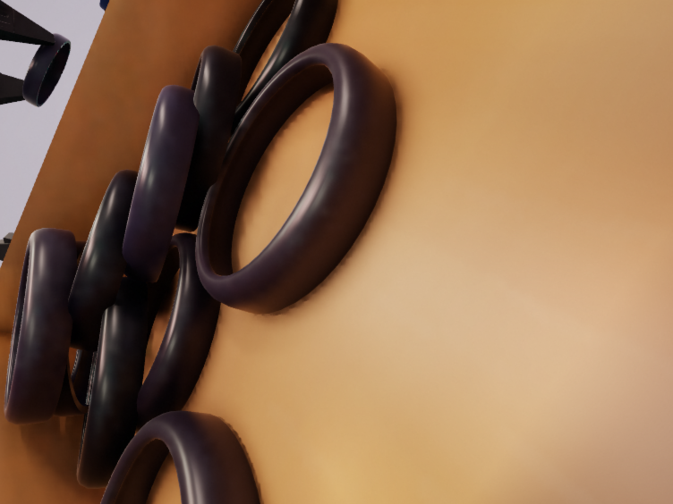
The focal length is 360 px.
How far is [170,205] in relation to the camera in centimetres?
11.0

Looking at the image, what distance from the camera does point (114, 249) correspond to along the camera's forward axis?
4.58 inches

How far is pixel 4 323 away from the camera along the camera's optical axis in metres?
0.18

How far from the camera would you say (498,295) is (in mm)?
54

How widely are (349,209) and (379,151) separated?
0.01 meters

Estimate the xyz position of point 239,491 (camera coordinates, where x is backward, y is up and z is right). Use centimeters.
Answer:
(-7.2, -4.9, -2.0)

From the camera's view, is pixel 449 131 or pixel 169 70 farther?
pixel 169 70

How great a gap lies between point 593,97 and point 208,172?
0.11 meters

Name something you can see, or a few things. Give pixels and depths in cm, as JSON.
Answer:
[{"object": "dark ring", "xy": [41, 65], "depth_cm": 31.9}]

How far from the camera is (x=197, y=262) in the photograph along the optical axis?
11.0cm

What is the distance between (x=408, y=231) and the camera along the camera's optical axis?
0.07 metres

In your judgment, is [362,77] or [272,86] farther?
[272,86]

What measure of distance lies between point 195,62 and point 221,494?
19.1 cm

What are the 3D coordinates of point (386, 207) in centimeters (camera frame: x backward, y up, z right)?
(-7.7, 0.9, 1.0)

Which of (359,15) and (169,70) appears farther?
(169,70)

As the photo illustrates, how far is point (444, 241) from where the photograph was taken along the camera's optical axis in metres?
0.06

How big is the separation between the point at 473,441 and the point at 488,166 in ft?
0.14

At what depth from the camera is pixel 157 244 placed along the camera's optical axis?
11.4 cm
